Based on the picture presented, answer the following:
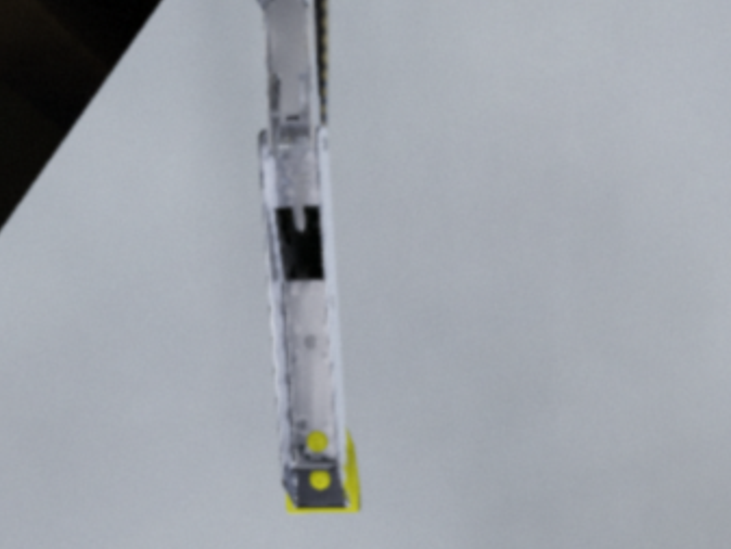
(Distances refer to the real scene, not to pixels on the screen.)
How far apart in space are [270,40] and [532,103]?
0.687 ft

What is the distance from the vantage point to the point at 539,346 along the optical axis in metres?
0.495

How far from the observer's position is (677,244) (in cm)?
49.3

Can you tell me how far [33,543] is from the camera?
20.33 inches

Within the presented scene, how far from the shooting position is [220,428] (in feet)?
1.680

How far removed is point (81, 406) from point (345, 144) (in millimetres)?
139

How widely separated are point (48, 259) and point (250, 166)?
86mm

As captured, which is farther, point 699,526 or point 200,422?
point 200,422

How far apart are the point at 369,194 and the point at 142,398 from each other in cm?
11.3

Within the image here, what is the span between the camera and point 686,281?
0.489 m

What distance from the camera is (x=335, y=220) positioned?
0.522 m

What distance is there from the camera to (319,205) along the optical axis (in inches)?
12.55

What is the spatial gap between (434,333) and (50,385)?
0.481 feet

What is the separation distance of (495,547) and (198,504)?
108mm

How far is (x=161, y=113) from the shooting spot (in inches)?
21.53

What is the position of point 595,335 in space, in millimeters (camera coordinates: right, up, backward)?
(80, -21, -492)

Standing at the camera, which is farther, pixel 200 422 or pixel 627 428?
pixel 200 422

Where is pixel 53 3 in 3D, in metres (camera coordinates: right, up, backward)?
(-0.136, 0.118, -0.610)

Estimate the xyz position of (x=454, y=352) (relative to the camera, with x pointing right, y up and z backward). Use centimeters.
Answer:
(3.2, -2.8, -50.0)

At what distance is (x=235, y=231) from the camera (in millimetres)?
529
